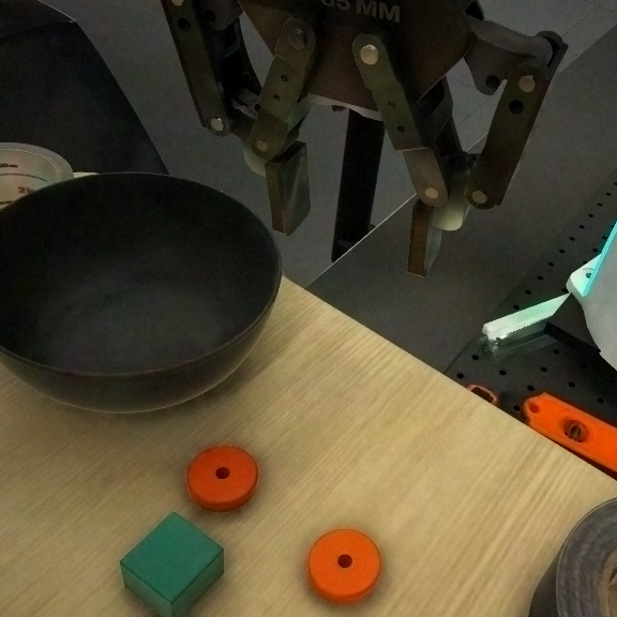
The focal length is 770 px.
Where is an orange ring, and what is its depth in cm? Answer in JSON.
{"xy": [354, 587], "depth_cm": 37.8}
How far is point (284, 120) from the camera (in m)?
0.279
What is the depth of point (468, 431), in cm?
47.2
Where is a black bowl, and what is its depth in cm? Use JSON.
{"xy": [144, 262], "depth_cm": 51.3}
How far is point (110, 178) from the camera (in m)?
0.487
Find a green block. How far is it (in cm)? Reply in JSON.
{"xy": [174, 565], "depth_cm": 35.6}
